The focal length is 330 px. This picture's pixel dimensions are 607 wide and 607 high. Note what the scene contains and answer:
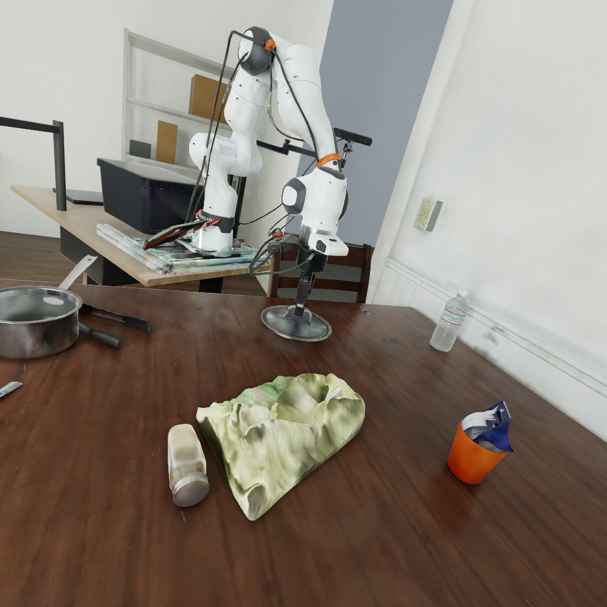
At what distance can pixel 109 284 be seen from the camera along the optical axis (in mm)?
1395

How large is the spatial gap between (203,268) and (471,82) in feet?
3.814

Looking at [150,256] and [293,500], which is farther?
[150,256]

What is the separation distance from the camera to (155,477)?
43.1 cm

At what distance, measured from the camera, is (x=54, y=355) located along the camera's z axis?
23.53 inches

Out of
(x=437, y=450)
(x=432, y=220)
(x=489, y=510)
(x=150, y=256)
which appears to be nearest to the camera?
(x=489, y=510)

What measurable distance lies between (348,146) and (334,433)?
1230 mm

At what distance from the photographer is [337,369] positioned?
30.69 inches

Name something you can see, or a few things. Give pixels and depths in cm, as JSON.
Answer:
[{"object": "yellow-green cloth", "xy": [283, 437], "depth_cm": 49.1}, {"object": "chair", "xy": [354, 254], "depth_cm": 126.4}, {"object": "silver pot lid", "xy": [278, 320], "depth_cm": 85.4}, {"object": "glass spice shaker", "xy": [178, 438], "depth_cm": 44.9}, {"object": "silver saucepan", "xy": [53, 319], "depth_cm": 56.3}, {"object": "clear water bottle", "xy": [451, 310], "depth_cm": 96.1}]

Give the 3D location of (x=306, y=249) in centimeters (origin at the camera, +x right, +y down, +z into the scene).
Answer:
(0.8, -13.3, 80.8)

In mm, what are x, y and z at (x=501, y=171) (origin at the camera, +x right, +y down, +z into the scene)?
(635, -422, 1055)

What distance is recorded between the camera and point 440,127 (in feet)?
4.270

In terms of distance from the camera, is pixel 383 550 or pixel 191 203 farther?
pixel 191 203

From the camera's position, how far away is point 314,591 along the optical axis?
35.6cm

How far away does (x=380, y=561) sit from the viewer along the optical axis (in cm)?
40.0

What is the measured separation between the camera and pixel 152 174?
48.81 inches

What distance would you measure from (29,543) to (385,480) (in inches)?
17.47

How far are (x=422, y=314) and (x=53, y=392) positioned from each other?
1160mm
